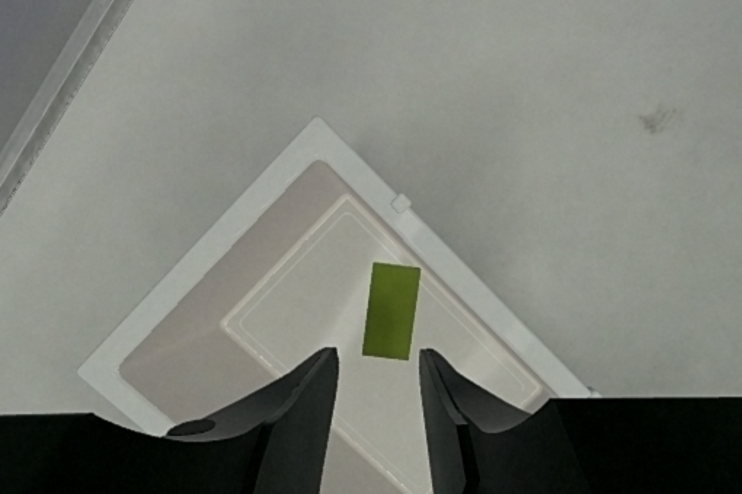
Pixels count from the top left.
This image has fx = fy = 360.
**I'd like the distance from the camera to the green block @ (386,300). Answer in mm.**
approx. 190mm

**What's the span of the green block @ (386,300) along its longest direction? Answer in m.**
approx. 0.050m

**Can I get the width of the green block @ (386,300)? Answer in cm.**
approx. 2.5cm

